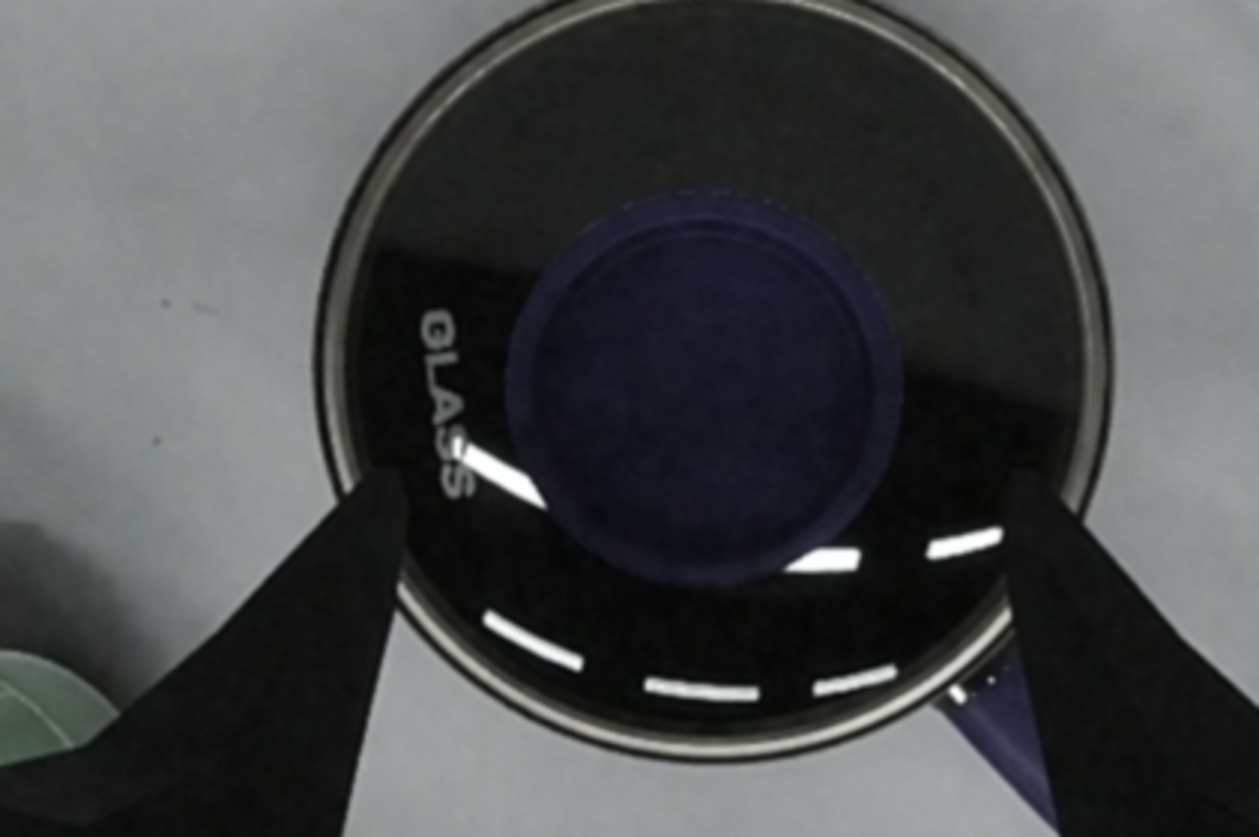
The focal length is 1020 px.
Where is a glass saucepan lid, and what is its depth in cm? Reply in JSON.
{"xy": [737, 276], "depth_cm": 15.9}
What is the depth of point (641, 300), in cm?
15.9
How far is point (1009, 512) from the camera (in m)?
0.140
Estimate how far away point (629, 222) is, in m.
0.154
